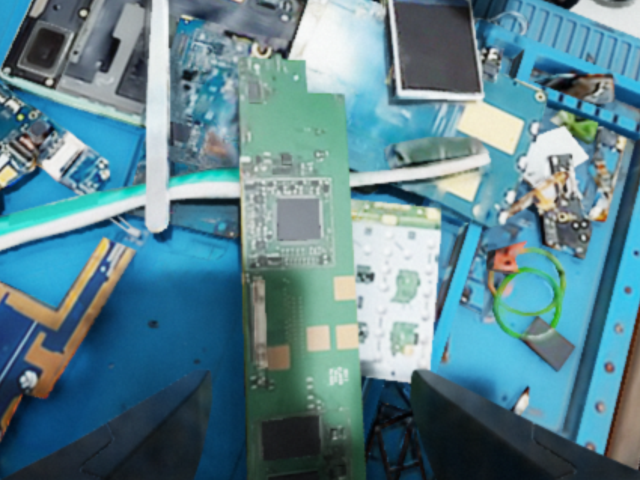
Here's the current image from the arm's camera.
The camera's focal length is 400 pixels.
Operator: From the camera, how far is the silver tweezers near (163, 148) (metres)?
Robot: 0.141 m
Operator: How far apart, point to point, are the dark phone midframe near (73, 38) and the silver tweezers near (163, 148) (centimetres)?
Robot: 6.5 cm
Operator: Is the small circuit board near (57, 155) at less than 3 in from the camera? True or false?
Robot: false
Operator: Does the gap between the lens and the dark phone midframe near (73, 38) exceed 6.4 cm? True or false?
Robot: true
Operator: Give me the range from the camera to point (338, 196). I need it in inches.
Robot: 5.7 in
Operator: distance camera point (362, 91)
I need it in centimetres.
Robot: 16.3 cm
